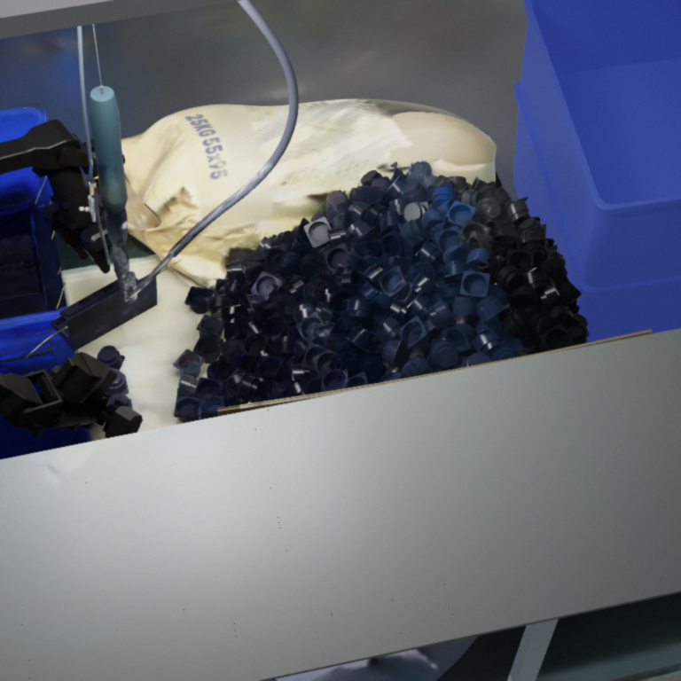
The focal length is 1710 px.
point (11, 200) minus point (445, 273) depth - 0.76 m.
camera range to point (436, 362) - 2.73 m.
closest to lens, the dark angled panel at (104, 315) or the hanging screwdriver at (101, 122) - The hanging screwdriver.
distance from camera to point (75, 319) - 2.94 m.
